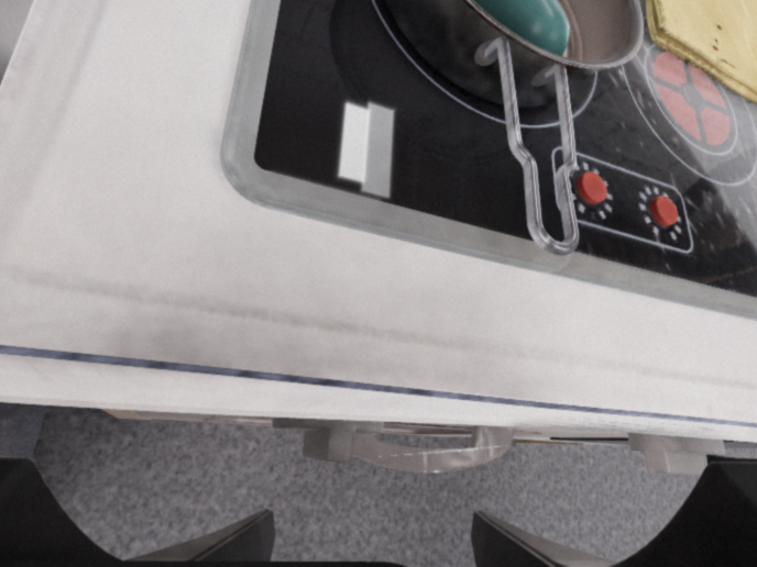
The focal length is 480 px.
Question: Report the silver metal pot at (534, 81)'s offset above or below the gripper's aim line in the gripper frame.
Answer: 12.4 cm up

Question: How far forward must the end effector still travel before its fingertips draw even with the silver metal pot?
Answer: about 5.4 cm

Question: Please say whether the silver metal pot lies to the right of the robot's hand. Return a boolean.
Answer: true

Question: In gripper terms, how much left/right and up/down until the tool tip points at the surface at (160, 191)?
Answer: 5.0 cm to the left; 10.1 cm up

